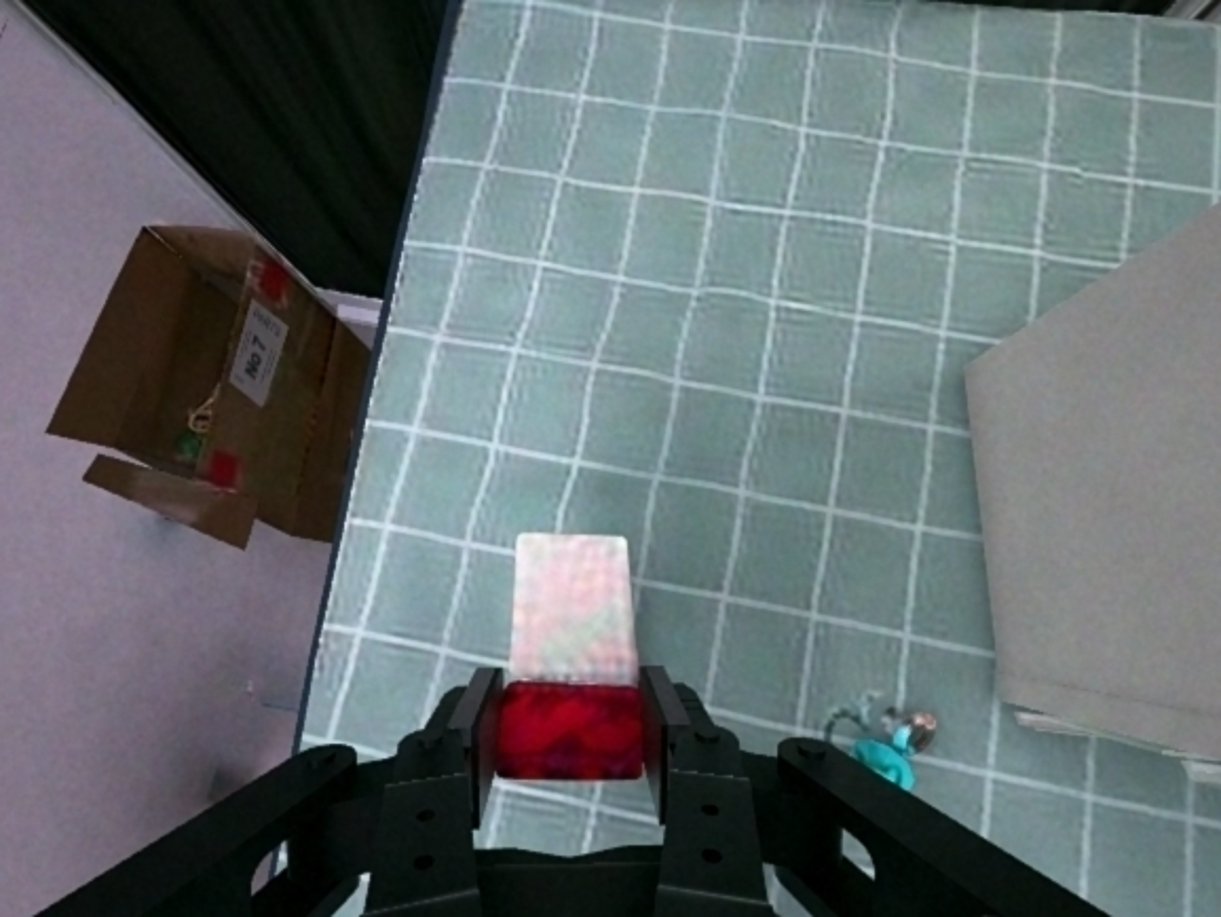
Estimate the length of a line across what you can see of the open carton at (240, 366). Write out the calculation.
True size ≈ 38.1 cm
Edge pixels: (174, 519), (285, 266)
Apparent size = √((285 - 174)² + (519 - 266)²) = 276 px
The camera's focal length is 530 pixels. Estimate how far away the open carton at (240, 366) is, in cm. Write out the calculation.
Distance from the camera = focal length · true size / apparent size = 530 · 38.1 / 276 = 73.2 cm
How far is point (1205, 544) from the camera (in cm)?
14.5
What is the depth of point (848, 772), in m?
0.092
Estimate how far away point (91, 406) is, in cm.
73.7
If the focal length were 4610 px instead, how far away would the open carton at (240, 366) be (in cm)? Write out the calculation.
Distance from the camera = focal length · true size / apparent size = 4610 · 38.1 / 276 = 636.4 cm
